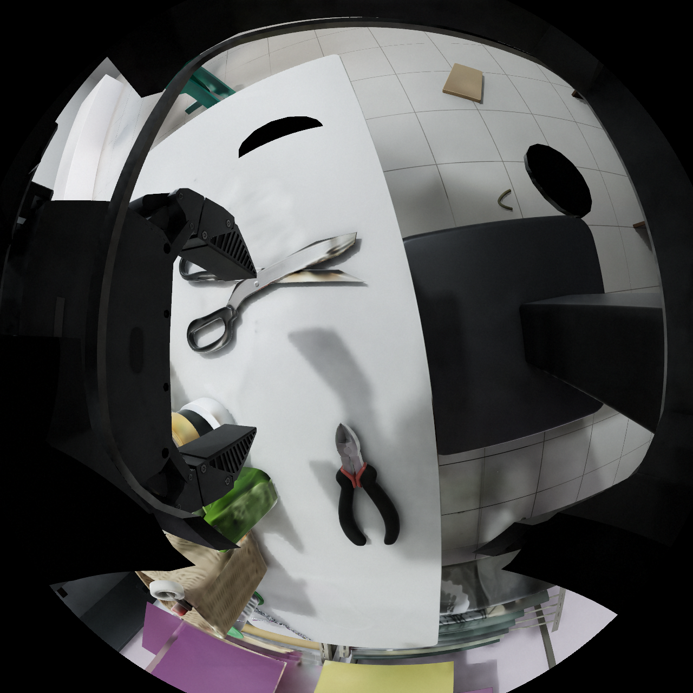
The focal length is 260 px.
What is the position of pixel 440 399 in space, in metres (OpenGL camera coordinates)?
(0.232, -0.131, -0.609)

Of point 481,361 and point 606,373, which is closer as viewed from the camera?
point 606,373

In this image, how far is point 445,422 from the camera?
615 mm

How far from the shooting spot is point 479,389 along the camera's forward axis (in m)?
0.585

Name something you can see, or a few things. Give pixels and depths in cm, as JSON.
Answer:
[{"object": "black handled scissors", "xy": [305, 258], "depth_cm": 21.8}, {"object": "white roll", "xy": [219, 418], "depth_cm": 25.1}]

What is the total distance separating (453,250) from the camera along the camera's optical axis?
0.552 meters

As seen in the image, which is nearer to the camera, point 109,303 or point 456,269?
point 109,303

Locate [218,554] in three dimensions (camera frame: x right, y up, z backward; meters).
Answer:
(-0.159, -0.258, -0.228)

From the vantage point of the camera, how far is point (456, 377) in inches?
23.37

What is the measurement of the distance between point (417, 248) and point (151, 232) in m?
0.589

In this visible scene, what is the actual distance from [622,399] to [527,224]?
48.0cm

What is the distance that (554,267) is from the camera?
496 millimetres

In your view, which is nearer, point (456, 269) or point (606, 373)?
point (606, 373)

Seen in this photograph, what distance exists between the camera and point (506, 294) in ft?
1.767

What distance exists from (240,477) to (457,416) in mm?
532

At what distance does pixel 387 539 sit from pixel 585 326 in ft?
1.332

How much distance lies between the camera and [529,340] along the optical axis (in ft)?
1.674

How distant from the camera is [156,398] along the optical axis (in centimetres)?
6.7
